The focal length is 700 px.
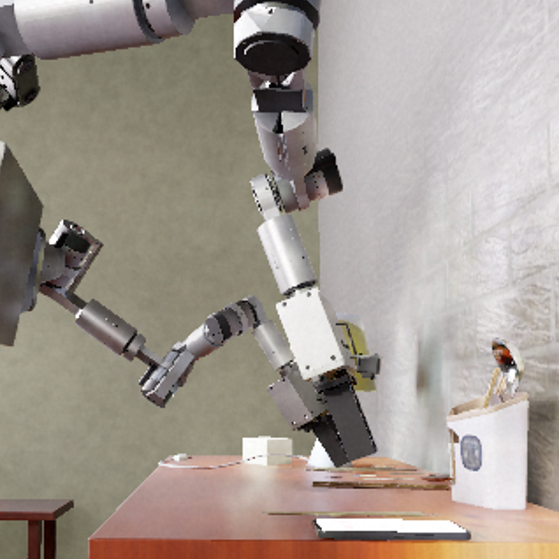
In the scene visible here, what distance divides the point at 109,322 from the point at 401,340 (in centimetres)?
82.7

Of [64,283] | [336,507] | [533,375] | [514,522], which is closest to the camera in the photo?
[514,522]

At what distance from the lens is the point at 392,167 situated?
2.038 m

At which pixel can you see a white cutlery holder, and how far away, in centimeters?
[480,471], 98.1 centimeters

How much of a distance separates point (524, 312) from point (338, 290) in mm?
1784

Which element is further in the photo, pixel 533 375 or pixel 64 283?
pixel 64 283

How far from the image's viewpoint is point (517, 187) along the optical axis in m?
1.192

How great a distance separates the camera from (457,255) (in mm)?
1464

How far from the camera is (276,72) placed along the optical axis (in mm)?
564

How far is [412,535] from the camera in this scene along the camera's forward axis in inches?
28.49

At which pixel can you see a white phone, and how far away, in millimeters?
[440,528], 748 millimeters

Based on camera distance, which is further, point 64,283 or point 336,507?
point 64,283

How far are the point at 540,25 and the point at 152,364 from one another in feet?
2.886

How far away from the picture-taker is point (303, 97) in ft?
1.966

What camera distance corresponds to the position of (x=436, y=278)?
159.7 centimetres

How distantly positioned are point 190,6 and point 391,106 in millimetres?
1563

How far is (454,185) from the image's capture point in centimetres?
150.4

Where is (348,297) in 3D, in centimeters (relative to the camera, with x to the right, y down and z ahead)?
(25.1, 7.9, 267.2)

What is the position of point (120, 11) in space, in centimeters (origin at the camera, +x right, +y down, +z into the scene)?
(-12.7, -20.7, 56.7)
